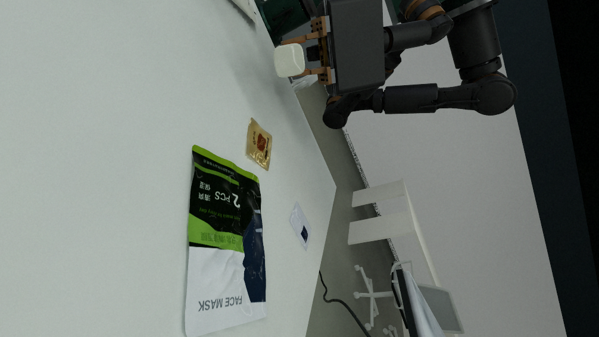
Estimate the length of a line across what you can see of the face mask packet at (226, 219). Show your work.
Real span ≈ 16.3 cm
Edge pixels: (226, 159), (226, 328)
Span in the image = 328 − 159 = 169 px
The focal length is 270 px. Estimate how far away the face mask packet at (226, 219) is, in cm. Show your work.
Distance from the camera = focal length × real span ÷ span in the image = 270 × 16.3 ÷ 169 = 26.0 cm
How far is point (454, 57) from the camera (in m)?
0.66
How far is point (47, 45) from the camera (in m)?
0.18
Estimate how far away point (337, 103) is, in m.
0.68
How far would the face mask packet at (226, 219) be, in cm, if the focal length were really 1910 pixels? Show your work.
Distance from the camera = focal length × real span ÷ span in the image = 1910 × 16.3 ÷ 169 = 184.2 cm
